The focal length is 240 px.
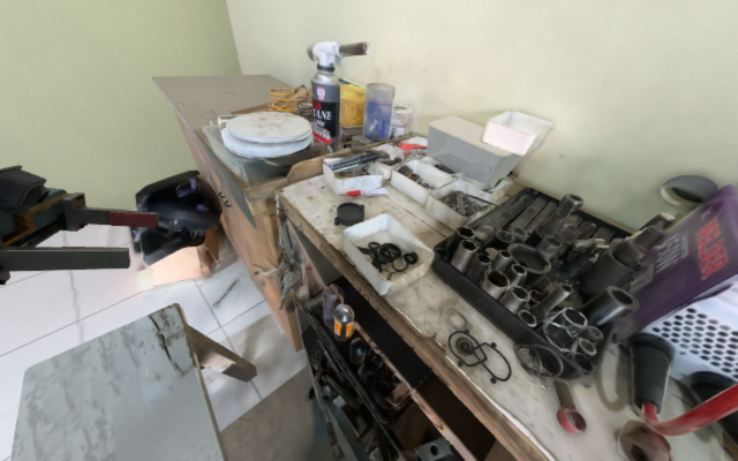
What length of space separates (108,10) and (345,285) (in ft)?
5.67

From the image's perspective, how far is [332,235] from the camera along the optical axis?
39.8 centimetres

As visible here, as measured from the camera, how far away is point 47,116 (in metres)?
1.18

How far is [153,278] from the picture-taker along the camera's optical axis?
1183 mm

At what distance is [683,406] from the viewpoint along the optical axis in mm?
257

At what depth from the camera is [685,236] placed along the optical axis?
1.066ft

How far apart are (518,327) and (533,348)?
27 millimetres

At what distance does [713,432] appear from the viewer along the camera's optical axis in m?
0.24

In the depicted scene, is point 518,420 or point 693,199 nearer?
point 518,420

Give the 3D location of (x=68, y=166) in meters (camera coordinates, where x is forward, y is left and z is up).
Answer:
(1.322, 1.686, 0.359)

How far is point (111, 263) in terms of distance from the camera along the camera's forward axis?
0.20 m

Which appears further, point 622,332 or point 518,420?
point 622,332

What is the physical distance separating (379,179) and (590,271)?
0.38 m

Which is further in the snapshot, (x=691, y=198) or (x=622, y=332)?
(x=691, y=198)

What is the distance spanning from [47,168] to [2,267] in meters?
1.88

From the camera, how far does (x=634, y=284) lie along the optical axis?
0.36 meters

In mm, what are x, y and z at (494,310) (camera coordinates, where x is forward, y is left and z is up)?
(299, -159, -102)
